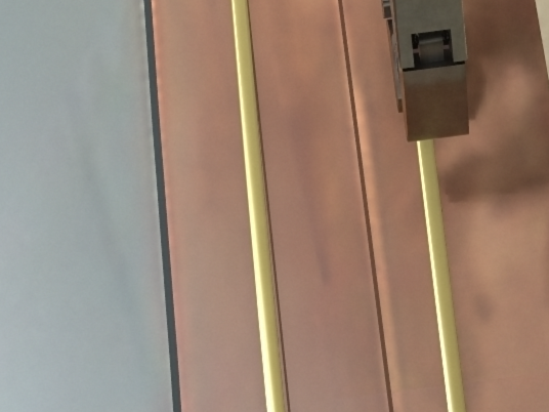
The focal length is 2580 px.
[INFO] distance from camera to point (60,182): 4.7 ft
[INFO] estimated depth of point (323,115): 4.7 ft
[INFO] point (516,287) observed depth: 4.5 ft
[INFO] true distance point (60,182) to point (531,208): 0.9 ft
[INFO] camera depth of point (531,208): 4.6 ft
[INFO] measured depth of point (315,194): 4.6 ft
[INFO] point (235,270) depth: 4.6 ft
